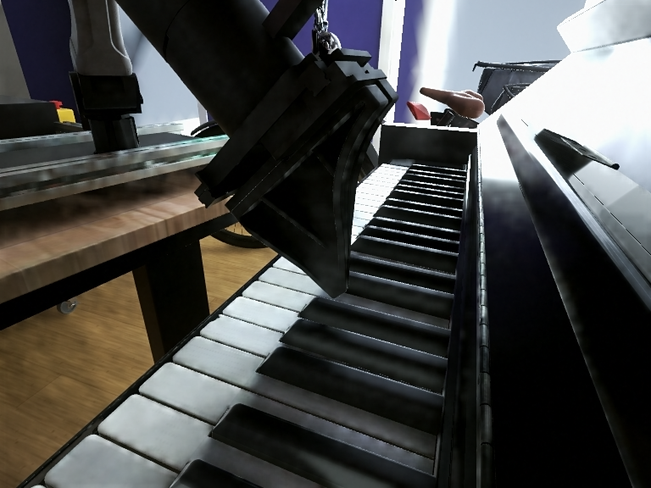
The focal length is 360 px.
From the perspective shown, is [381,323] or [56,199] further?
[56,199]

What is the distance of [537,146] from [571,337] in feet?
0.189

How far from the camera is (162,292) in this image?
0.586m

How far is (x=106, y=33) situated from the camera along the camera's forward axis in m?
0.446

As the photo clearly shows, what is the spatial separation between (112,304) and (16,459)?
669 mm

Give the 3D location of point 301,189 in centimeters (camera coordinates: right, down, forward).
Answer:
(-1.3, -3.0, 19.9)

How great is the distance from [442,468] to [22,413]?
132.6 cm

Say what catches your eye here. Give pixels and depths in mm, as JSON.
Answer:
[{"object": "white piano key", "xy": [242, 373], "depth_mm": 195}]

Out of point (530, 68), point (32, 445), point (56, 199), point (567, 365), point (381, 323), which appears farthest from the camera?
point (530, 68)

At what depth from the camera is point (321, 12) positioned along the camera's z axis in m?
1.232

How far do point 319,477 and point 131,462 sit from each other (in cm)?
7.7

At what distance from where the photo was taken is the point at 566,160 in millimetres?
126

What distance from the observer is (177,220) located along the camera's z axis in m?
0.537

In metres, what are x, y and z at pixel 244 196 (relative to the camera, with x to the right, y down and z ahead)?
(-0.043, -0.025, 0.193)

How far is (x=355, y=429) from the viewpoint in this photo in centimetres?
17.0

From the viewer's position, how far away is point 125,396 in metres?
0.199

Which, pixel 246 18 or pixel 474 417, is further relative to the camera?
pixel 246 18

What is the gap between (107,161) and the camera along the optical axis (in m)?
0.497
